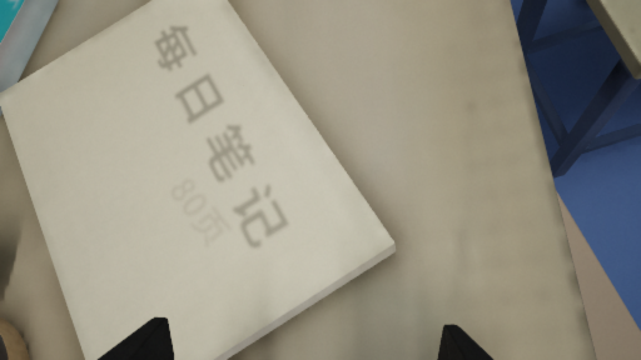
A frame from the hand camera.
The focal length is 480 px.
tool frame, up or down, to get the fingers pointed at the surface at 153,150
Down
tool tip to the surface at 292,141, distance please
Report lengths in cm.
12.9 cm
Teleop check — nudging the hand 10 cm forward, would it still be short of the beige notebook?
Yes
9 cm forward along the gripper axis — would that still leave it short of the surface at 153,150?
Yes
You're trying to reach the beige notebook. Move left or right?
Left
